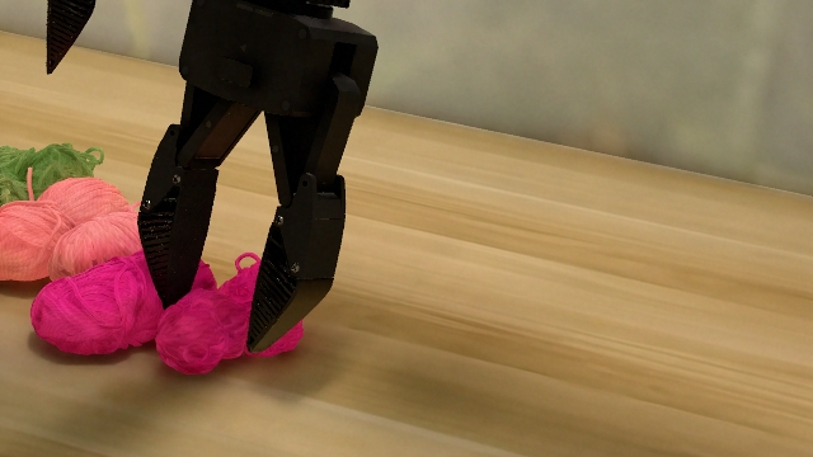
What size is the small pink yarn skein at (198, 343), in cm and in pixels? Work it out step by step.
Physical size: about 4.4 cm
Edges: (191, 374), (211, 290)
Size in pixels = sqrt((211 - 191)^2 + (374 - 290)^2) = 86 px
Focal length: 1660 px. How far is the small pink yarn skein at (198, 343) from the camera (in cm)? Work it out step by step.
Depth = focal length * physical size / size in pixels = 1660 * 4.4 / 86 = 84.9 cm
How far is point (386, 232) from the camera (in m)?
1.022
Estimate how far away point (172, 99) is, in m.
1.213
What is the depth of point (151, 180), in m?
0.856
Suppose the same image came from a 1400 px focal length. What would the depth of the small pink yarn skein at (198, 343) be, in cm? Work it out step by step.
Depth = focal length * physical size / size in pixels = 1400 * 4.4 / 86 = 71.6 cm
